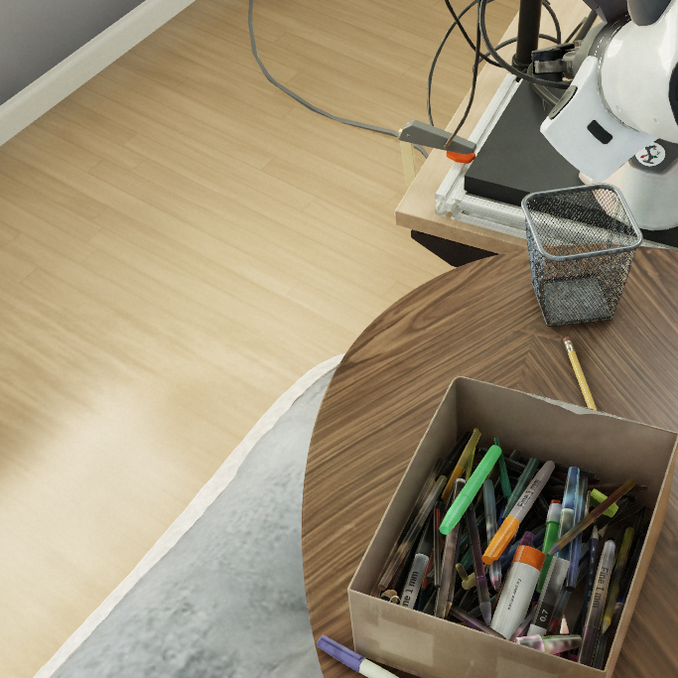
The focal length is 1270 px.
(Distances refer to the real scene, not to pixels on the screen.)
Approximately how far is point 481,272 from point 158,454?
1.191 meters

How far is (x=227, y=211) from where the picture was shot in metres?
2.826

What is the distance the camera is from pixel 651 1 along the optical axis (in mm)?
849

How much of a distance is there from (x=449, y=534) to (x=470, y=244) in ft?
2.397

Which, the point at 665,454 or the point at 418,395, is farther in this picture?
the point at 418,395

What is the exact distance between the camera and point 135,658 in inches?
62.36

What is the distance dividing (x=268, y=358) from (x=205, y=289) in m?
0.240

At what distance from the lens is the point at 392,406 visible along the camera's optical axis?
1.216 m

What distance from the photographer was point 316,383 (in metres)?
1.949

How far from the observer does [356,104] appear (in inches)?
120.54

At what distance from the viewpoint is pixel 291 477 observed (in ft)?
5.774

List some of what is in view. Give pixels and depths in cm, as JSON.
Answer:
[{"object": "grey mesh penholder", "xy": [565, 303], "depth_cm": 124.6}]

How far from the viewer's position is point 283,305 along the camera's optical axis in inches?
103.56

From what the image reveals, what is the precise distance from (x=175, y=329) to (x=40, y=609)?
2.200 ft

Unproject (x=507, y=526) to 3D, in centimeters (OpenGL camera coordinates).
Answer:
(13.8, -15.4, -103.6)

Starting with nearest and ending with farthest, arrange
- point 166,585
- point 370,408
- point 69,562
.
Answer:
point 370,408 < point 166,585 < point 69,562

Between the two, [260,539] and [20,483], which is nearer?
[260,539]

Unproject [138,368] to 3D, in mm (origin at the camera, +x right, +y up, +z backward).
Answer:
(-399, -59, -2528)
